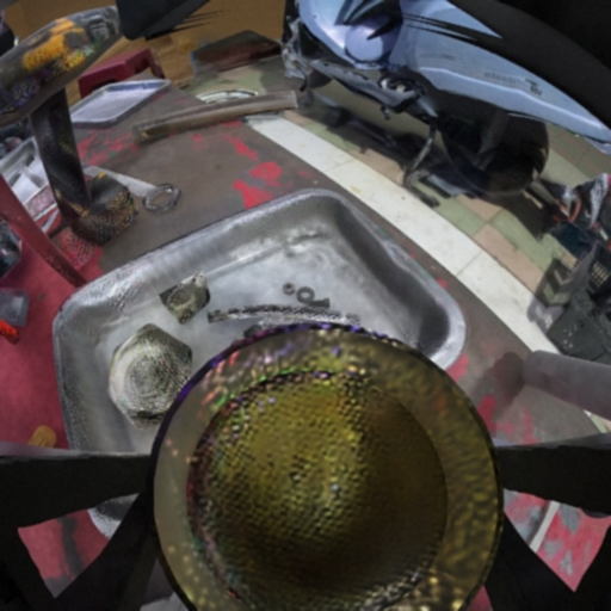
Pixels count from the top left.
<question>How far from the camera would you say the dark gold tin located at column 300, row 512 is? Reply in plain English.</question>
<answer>Along the camera's viewing axis, the dark gold tin located at column 300, row 512 is 2.8 in out.</answer>
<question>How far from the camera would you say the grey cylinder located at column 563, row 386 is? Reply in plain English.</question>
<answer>Along the camera's viewing axis, the grey cylinder located at column 563, row 386 is 6.0 in out.</answer>
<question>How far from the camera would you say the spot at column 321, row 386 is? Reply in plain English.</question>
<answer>Along the camera's viewing axis, the spot at column 321, row 386 is 3.6 in out.</answer>
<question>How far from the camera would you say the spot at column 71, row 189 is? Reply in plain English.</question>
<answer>Along the camera's viewing axis, the spot at column 71, row 189 is 9.4 in out.</answer>
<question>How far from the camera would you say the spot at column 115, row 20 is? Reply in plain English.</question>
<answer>Along the camera's viewing axis, the spot at column 115, row 20 is 6.1 in out.</answer>
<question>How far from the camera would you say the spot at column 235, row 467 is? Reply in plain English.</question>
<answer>Along the camera's viewing axis, the spot at column 235, row 467 is 3.1 in out.</answer>
